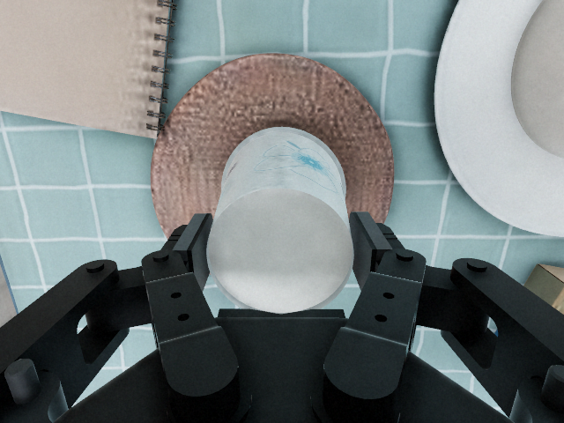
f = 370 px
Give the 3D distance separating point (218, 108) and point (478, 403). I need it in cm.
Looks like 19.3 centimeters.
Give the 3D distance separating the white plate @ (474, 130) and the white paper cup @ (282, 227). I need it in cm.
Looks like 15.0 centimeters.
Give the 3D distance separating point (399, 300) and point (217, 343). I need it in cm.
Looks like 4.2 centimeters.
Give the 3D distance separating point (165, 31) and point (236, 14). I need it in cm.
Looks like 4.1 centimeters.
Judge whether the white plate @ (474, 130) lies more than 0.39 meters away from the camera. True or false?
False
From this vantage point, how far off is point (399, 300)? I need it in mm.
It's about 83 millimeters away.
